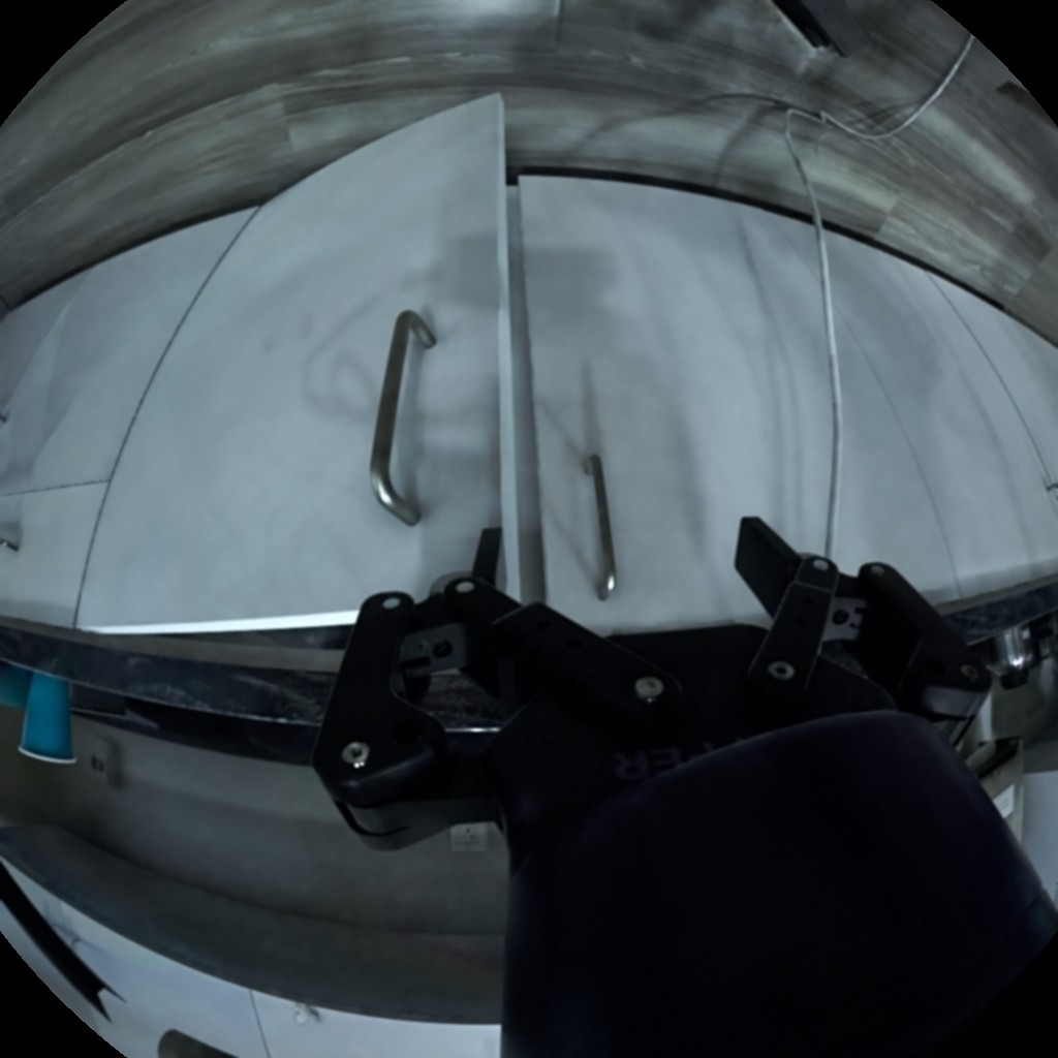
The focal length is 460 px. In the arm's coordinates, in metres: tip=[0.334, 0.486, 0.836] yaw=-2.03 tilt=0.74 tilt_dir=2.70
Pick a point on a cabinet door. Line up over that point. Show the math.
Cabinet door: at (325, 446)
Spot straight below the gripper: (527, 80)
Offset right in the picture ≈ -0.139 m
Offset up in the picture ≈ -0.024 m
Picture right, in the arm's axes = (cos(yaw), sin(yaw)) = (cos(-2.03), sin(-2.03)) = (-0.443, -0.896)
Picture up, in the arm's axes = (-sin(yaw), cos(yaw)) = (0.896, -0.443)
Move = offset right × picture right + offset up × picture up = -0.139 × (-0.443, -0.896) + (-0.024) × (0.896, -0.443) = (0.040, 0.135) m
New position = tip + move = (0.334, 0.486) + (0.040, 0.135) = (0.374, 0.621) m
Length of the move = √(0.040² + 0.135²) = 0.141 m
Lined up to begin with (within 0.02 m)? 0.141 ≥ 0.02, so no
